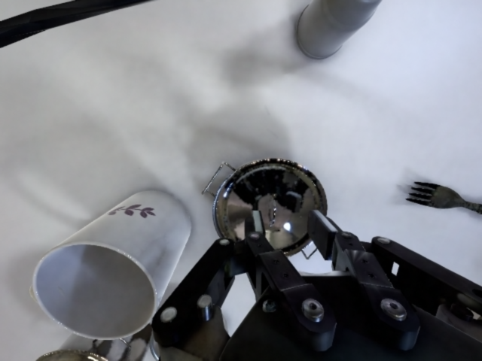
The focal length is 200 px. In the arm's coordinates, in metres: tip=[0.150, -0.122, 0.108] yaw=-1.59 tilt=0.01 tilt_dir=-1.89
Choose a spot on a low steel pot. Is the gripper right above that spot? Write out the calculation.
Low steel pot: at (218, 231)
Where the gripper would land: (280, 213)
Gap right in the image ≈ -0.057 m
Gap up in the image ≈ -0.018 m
Image right, in the arm's axes = (cos(yaw), sin(yaw)) = (cos(-1.59), sin(-1.59)) = (-0.019, -1.000)
Image up, in the arm's axes = (-sin(yaw), cos(yaw)) = (1.000, -0.019)
Move = gap right × image right + gap up × image up = -0.057 × (-0.019, -1.000) + (-0.018) × (1.000, -0.019) = (-0.017, 0.057) m
Target = tip + move = (0.150, -0.122) + (-0.017, 0.057) = (0.133, -0.065) m
Distance to move = √((-0.017)² + 0.057²) = 0.059 m
Lined up (within 0.02 m)? 0.059 ≥ 0.02, so no
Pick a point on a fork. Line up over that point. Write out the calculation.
Fork: at (448, 201)
Where the gripper would land: (280, 213)
Gap right in the image ≈ 0.194 m
Gap up in the image ≈ -0.006 m (as if seen from straight overhead; perspective puts the point's pixel above the landing spot)
Image right, in the arm's axes = (cos(yaw), sin(yaw)) = (cos(-1.59), sin(-1.59)) = (-0.019, -1.000)
Image up, in the arm's axes = (-sin(yaw), cos(yaw)) = (1.000, -0.019)
Move = gap right × image right + gap up × image up = 0.194 × (-0.019, -1.000) + (-0.006) × (1.000, -0.019) = (-0.010, -0.194) m
Target = tip + move = (0.150, -0.122) + (-0.010, -0.194) = (0.140, -0.316) m
Distance to move = √((-0.010)² + (-0.194)²) = 0.194 m
Lined up already (within 0.02 m)? 0.194 ≥ 0.02, so no
